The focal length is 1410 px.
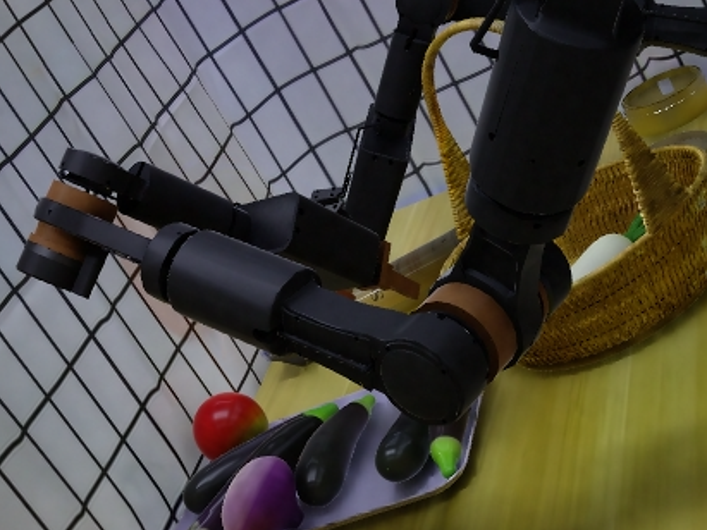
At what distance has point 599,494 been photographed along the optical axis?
101.3 cm

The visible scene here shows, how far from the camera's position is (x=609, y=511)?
3.243 ft

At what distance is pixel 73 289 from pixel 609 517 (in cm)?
40.9

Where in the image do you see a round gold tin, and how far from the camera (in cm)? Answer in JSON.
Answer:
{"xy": [661, 114], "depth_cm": 154.5}

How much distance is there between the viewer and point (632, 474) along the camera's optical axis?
1.015 metres

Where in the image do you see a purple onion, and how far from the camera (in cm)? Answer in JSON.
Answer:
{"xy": [258, 506], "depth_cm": 114.6}

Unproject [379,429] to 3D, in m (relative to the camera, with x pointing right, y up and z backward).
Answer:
(0.023, -0.147, -1.271)

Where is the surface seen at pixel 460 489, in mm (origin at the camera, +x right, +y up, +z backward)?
(84, -177, -1116)

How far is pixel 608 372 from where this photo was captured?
116.0 centimetres

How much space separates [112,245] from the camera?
981mm

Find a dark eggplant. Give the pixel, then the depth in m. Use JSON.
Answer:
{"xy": [332, 437], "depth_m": 1.213}

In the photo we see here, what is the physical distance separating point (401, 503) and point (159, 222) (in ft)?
0.964

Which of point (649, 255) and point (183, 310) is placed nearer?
point (183, 310)

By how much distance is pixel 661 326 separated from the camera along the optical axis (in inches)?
46.22

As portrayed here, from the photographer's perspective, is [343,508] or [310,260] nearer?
[310,260]

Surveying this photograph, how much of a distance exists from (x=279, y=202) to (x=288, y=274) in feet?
0.569

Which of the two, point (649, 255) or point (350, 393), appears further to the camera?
point (350, 393)

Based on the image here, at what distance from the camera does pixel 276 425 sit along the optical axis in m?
1.306

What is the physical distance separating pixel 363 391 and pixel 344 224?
0.290m

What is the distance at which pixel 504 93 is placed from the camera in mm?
765
